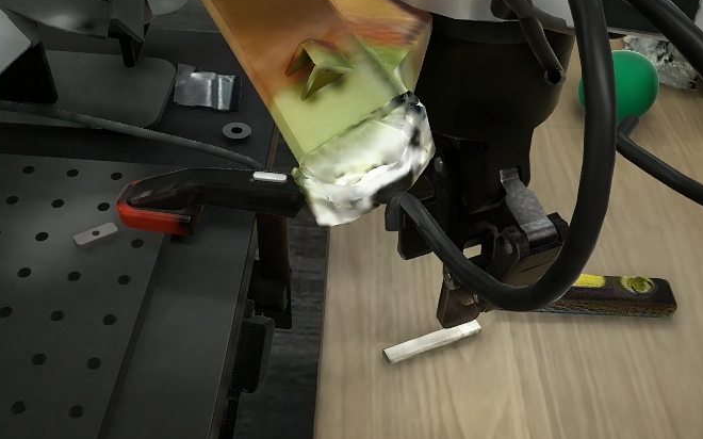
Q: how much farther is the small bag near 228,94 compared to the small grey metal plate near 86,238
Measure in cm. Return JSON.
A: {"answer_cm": 11.8}
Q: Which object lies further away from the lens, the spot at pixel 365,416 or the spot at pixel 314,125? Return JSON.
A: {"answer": "spot at pixel 365,416"}
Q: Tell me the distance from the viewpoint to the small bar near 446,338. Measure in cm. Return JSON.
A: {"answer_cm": 44.3}
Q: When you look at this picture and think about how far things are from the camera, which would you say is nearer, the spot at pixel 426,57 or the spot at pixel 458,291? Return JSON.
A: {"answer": "spot at pixel 426,57"}
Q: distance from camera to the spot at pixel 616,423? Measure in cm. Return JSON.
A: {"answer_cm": 41.3}
